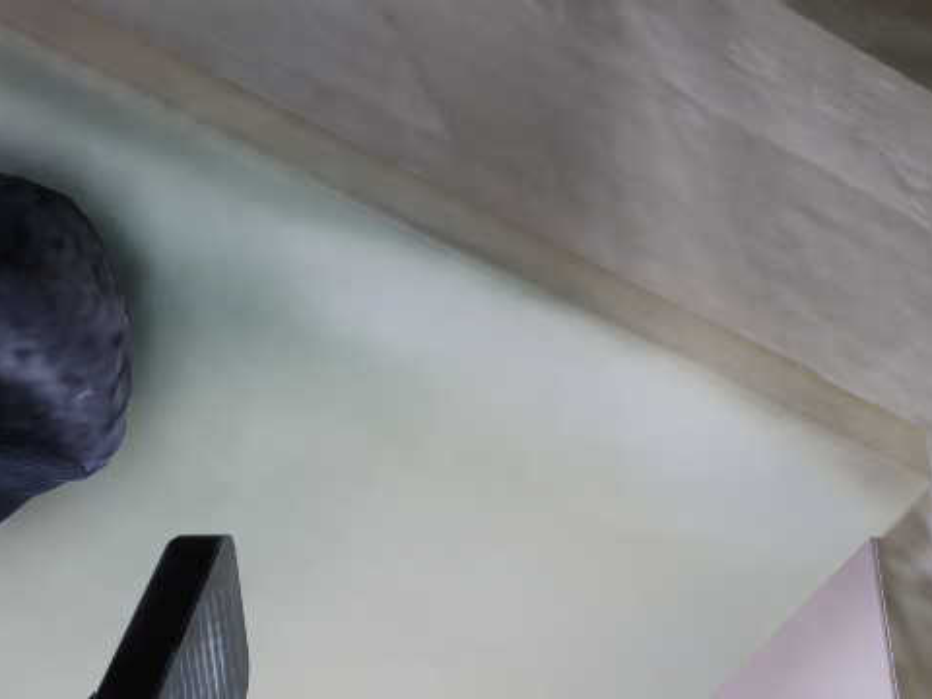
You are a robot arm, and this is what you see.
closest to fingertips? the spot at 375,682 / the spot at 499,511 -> spot at 499,511
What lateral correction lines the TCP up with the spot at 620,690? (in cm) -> 0.1 to the right
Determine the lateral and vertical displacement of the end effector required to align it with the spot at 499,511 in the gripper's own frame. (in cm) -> 2.2 to the left, 4.7 down
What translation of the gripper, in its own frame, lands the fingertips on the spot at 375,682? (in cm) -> 5.0 to the left, 9.6 down, 9.6 forward
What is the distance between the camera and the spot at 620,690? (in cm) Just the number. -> 31.1
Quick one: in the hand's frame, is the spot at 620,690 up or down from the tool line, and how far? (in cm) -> 9.6 down
